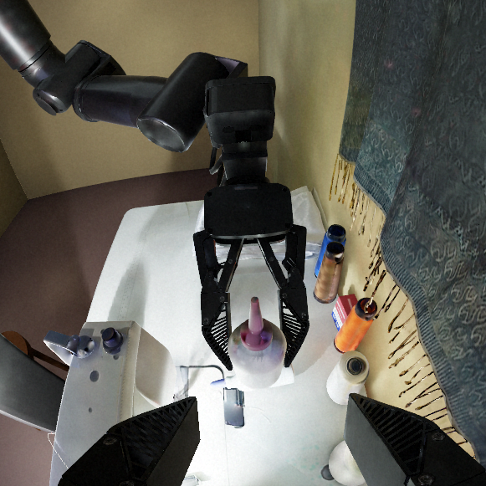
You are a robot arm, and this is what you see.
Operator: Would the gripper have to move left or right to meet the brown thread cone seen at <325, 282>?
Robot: Right, no doubt.
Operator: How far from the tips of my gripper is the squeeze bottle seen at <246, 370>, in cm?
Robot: Roughly 7.8 cm.
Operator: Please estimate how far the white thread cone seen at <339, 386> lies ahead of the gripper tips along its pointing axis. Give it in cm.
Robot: 22.3 cm forward.
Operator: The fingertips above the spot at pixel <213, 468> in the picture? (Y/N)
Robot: Y.
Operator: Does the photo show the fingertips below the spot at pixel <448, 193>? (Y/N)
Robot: Y.
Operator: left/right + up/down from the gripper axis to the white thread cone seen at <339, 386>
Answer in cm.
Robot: It's 9.8 cm right and 8.9 cm down.
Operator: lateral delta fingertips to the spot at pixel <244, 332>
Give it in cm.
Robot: Close to 1.9 cm left.
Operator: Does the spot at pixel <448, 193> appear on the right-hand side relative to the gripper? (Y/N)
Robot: Y
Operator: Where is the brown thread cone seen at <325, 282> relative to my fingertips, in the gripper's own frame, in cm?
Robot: It's 10.2 cm right, 5.4 cm up and 35.0 cm forward in the gripper's frame.
